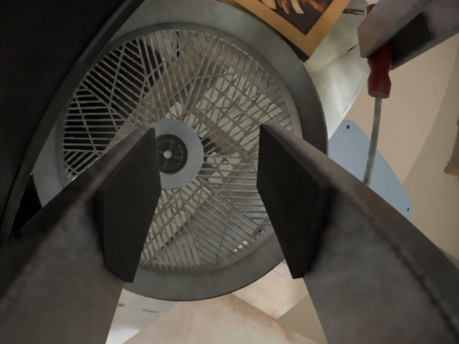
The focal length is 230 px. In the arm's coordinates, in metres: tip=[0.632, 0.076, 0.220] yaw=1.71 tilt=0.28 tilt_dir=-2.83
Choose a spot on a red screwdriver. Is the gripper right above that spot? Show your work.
Red screwdriver: at (377, 87)
Spot straight below the gripper: (214, 141)
Gap right in the image ≈ 0.121 m
Gap up in the image ≈ 0.043 m
Image right, in the arm's axes = (cos(yaw), sin(yaw)) = (cos(1.71), sin(1.71)) = (-0.139, 0.990)
Image up, in the arm's axes = (-sin(yaw), cos(yaw)) = (-0.990, -0.139)
Move = gap right × image right + gap up × image up = 0.121 × (-0.139, 0.990) + 0.043 × (-0.990, -0.139) = (-0.059, 0.114) m
Target = tip + move = (0.632, 0.076) + (-0.059, 0.114) = (0.573, 0.190) m
Distance to move = √((-0.059)² + 0.114²) = 0.128 m
Lined up (within 0.02 m)? 0.128 ≥ 0.02, so no
